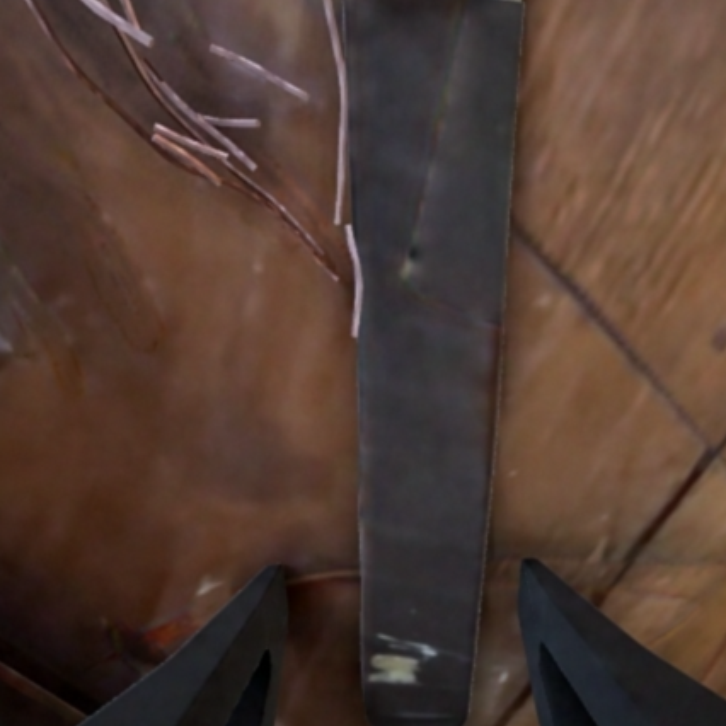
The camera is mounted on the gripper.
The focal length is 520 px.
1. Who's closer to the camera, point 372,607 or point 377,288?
point 377,288
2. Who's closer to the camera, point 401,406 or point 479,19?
point 479,19
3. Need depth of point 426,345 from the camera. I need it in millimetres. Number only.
81
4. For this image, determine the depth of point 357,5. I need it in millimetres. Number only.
65
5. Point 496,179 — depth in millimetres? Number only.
71
